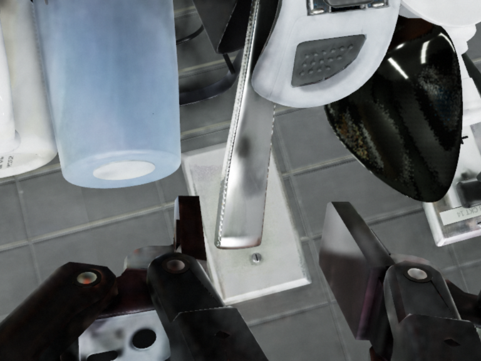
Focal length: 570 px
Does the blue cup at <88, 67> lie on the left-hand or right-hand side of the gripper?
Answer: In the photo, the blue cup at <88, 67> is found to the left of the gripper.
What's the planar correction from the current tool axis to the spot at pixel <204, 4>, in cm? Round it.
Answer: To face the spot at pixel <204, 4> head-on, the hand should translate 1 centimetre left and 6 centimetres up.
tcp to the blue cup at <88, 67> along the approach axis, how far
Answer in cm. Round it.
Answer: The fingertips would draw even with the blue cup at <88, 67> after a forward move of 17 centimetres.
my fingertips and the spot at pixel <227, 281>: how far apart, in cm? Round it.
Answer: From the end effector fingertips to the spot at pixel <227, 281> it is 24 centimetres.
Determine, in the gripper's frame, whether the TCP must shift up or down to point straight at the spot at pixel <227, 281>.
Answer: In gripper coordinates, the vertical direction toward the spot at pixel <227, 281> is down.
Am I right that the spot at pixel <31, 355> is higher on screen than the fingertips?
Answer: No.
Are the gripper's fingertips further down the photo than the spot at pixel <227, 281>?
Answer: No.
